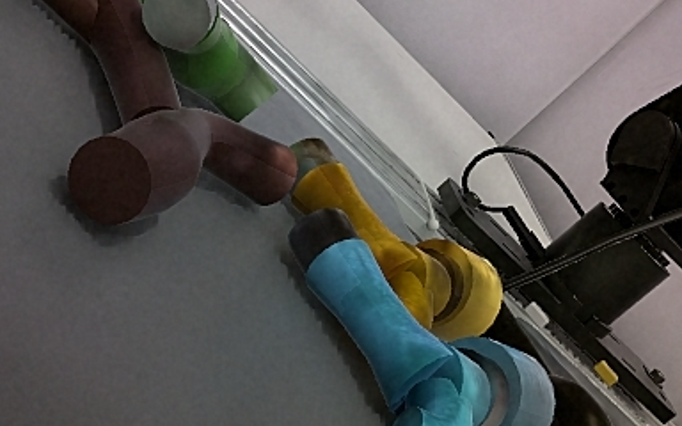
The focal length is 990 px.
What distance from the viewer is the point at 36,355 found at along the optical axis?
195 millimetres

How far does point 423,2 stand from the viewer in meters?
1.364

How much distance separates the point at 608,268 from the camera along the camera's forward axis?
0.592m

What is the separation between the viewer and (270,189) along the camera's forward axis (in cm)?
34.4

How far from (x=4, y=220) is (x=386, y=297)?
133 mm

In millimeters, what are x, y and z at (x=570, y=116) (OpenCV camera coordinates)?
(309, -130, 1322)

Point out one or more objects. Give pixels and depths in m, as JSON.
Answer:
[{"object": "light blue bent tube", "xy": [421, 375], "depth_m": 0.302}, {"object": "reddish-brown branching tube", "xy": [125, 187], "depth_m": 0.243}, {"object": "green branching tube", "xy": [194, 16], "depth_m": 0.316}]

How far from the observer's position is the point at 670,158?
580 mm

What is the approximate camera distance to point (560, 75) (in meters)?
1.396

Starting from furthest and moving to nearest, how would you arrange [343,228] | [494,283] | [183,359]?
[494,283]
[343,228]
[183,359]

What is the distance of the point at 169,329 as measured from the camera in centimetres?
24.4

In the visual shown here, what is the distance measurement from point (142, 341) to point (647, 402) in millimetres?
466

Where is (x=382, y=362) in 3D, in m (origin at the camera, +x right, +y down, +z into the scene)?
(0.013, 0.046, 0.305)

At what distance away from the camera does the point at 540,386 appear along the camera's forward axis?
0.330 m

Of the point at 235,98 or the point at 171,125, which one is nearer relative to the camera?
the point at 171,125

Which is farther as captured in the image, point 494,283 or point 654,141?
point 654,141

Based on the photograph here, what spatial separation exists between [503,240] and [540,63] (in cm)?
83.2

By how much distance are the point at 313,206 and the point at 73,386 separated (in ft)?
0.620
